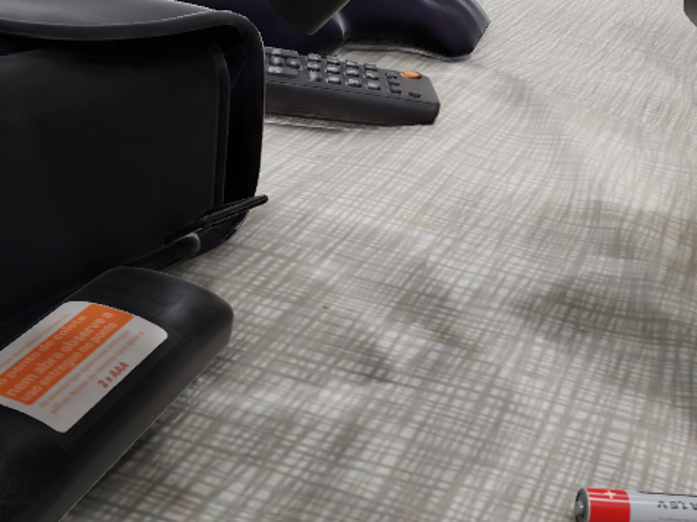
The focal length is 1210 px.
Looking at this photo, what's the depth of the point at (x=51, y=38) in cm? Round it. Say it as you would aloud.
thirty-four centimetres
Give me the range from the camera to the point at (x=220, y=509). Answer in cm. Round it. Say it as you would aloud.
twenty-nine centimetres
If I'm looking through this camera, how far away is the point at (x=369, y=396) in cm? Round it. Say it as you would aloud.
thirty-four centimetres
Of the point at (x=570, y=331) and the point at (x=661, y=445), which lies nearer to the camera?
the point at (x=661, y=445)
